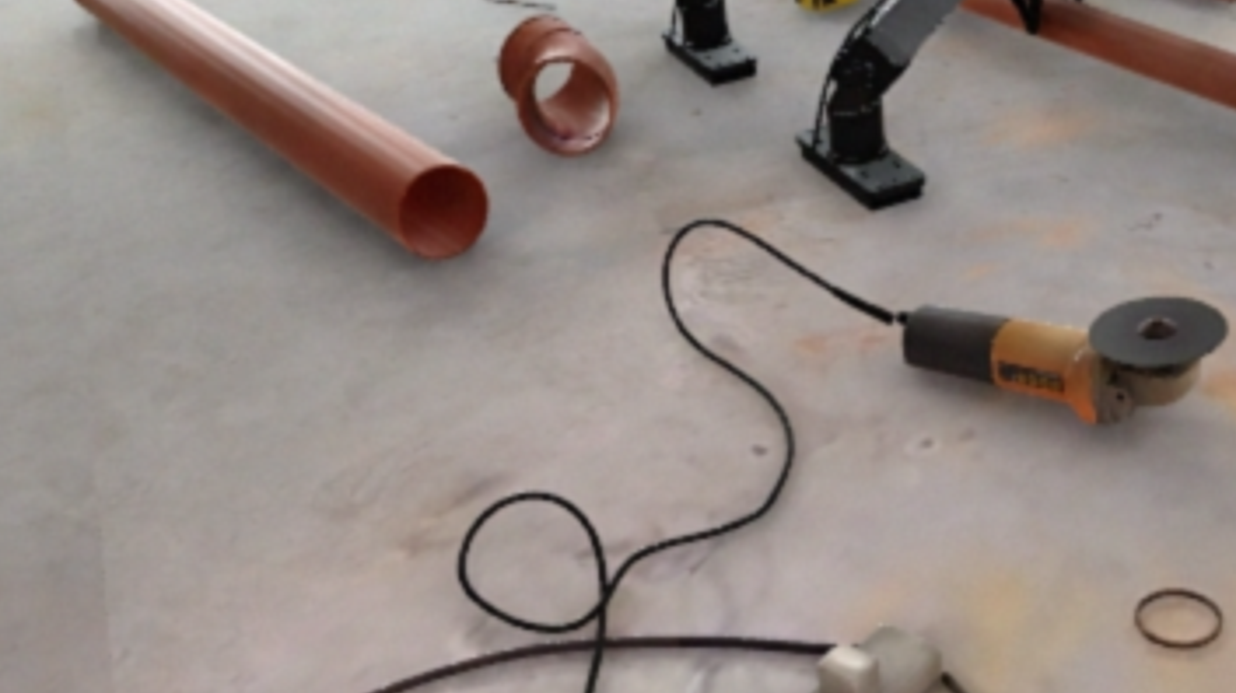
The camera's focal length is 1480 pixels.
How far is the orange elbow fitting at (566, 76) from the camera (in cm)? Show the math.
Real size ~ 12.7 cm
Endpoints: (521, 122), (594, 49)
Size in the image = sqrt((594 - 521)**2 + (122 - 49)**2) = 103 px
Distance from the camera = focal length * real size / size in the image = 1480 * 12.7 / 103 = 182.5 cm
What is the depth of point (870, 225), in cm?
156.3
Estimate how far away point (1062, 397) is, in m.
1.212
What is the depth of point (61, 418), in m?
1.428
